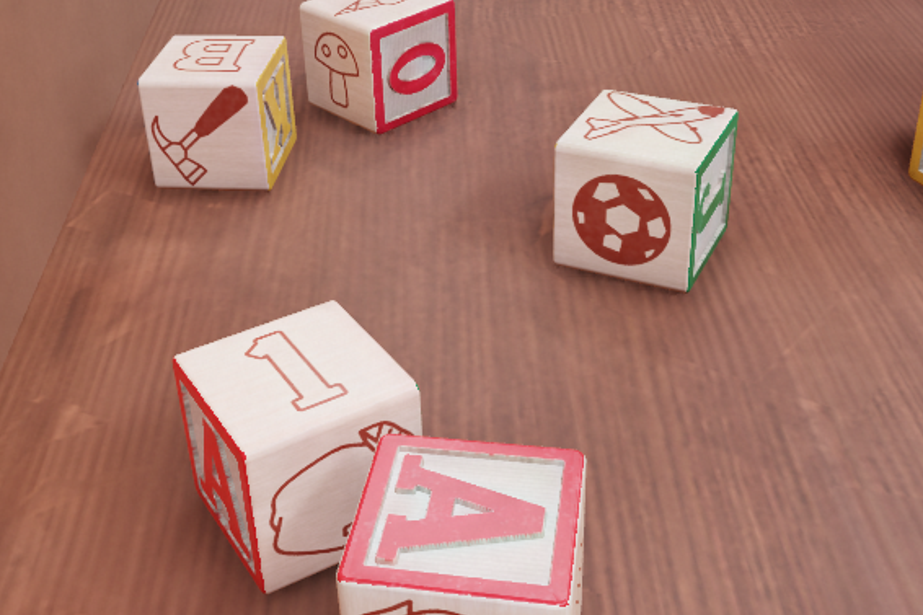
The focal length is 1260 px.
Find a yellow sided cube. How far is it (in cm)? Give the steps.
Position in the image: (242, 87)
Opposite edges: (216, 36), (216, 189)
Span in pixels = 189 − 36 = 153 px
Real span ≈ 3.9 cm
Distance from the camera = focal length × real span ÷ span in pixels = 1260 × 3.9 ÷ 153 = 32.1 cm
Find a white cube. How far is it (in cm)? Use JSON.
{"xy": [304, 392], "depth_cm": 19.3}
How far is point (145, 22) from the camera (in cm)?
41.1
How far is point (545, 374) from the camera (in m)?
0.242
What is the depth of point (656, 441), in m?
0.223
